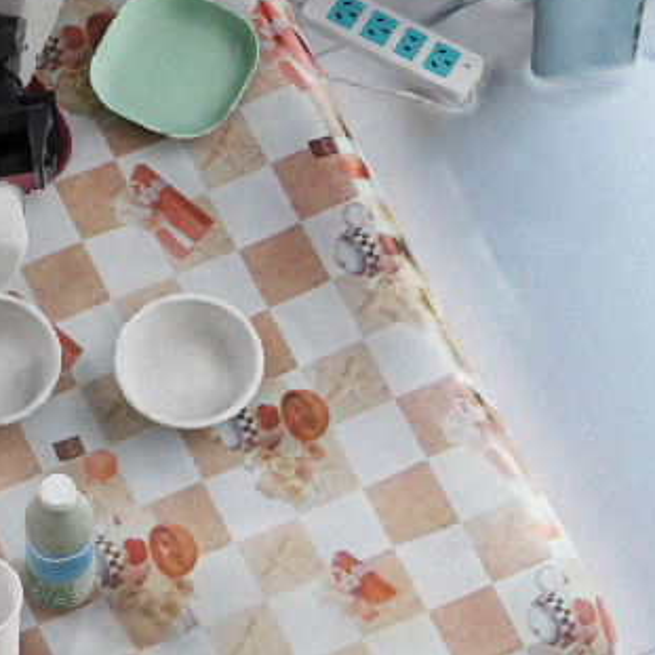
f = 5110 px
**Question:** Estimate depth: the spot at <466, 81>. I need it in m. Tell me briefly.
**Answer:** I'd say 5.41 m.

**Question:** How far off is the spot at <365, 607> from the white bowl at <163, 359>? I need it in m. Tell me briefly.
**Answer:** 0.31 m

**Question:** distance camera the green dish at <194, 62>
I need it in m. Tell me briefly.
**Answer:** The camera is 4.78 m from the green dish at <194, 62>.

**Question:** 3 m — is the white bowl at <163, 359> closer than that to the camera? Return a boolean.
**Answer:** false

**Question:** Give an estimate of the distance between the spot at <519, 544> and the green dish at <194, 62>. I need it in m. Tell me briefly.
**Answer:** The distance is about 0.57 m.

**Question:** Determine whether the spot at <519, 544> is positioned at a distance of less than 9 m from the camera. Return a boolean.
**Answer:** true

